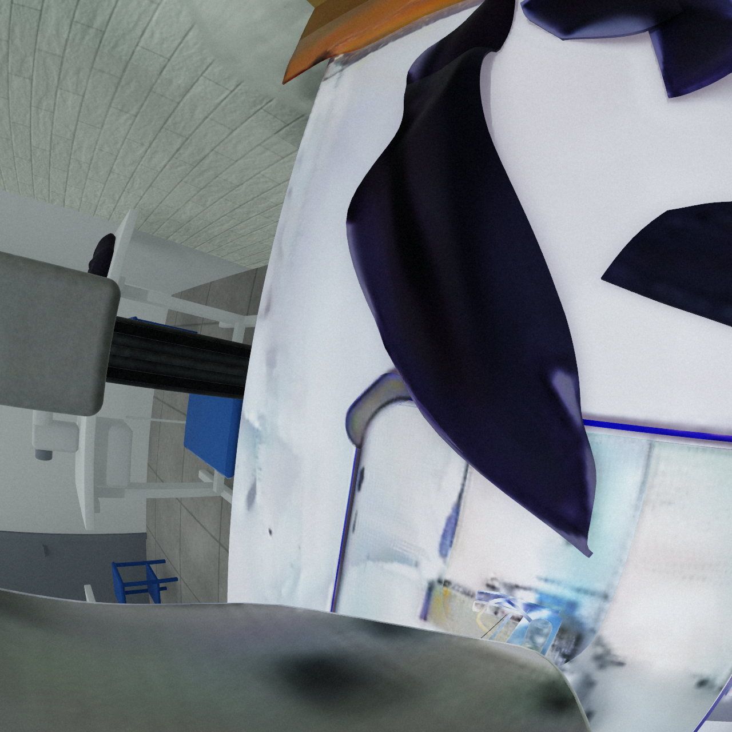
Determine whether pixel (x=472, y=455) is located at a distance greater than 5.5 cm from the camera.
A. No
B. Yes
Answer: B.
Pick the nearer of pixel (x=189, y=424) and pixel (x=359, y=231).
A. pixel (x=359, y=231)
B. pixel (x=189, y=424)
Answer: A.
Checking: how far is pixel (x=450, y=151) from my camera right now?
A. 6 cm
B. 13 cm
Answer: B.
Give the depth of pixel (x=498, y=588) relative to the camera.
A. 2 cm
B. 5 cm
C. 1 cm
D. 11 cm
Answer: D.
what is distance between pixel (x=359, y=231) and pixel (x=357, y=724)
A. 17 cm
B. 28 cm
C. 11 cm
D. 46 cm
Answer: A.
